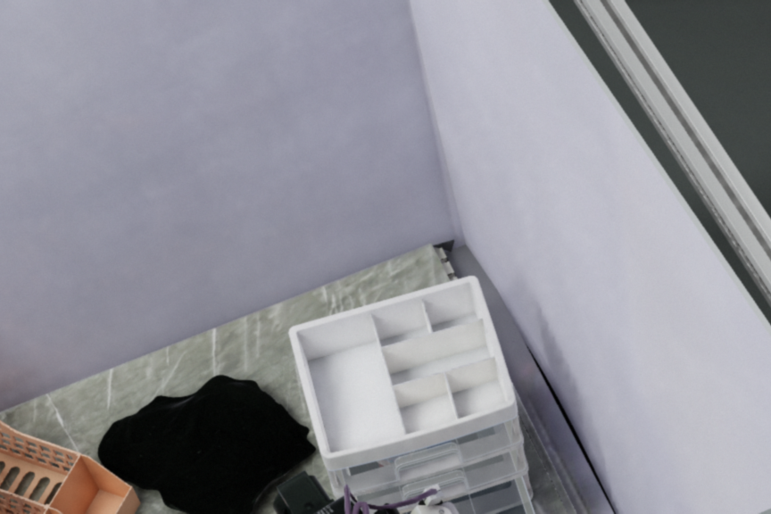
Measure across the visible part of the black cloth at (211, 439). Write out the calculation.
Real size ≈ 18.6 cm
Edge pixels: (158, 490), (262, 390)
Size in the image = √((262 - 158)² + (490 - 390)²) = 144 px
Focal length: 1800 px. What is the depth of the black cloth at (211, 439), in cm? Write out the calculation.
Depth = focal length × real size / size in the image = 1800 × 18.6 / 144 = 232.5 cm
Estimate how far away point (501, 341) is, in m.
2.444
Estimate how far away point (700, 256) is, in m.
1.417
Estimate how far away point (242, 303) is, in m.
2.467
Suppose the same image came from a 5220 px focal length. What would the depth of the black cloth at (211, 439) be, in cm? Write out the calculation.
Depth = focal length × real size / size in the image = 5220 × 18.6 / 144 = 674.3 cm
